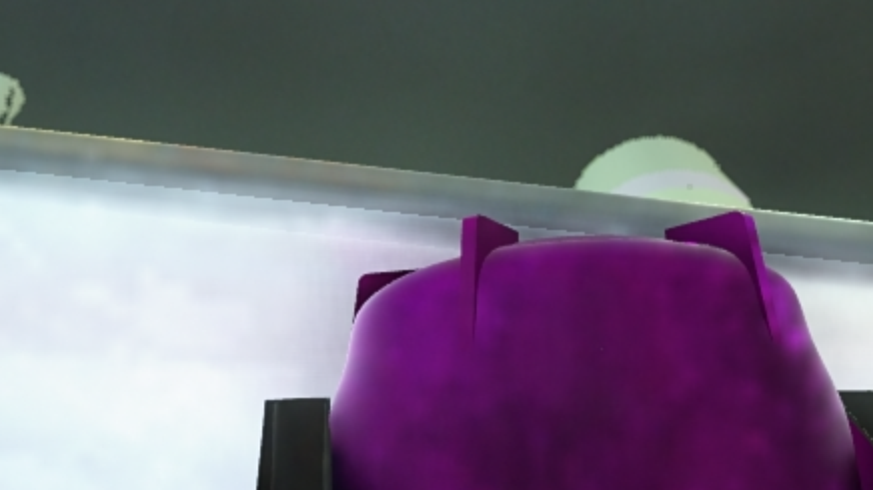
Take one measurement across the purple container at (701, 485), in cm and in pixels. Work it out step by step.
True size ≈ 5.0 cm
Edges: (332, 404), (836, 388)
Apparent size = √((836 - 332)² + (404 - 388)²) = 504 px
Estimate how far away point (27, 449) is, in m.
0.205
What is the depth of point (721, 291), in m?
0.141
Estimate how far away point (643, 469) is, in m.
0.131
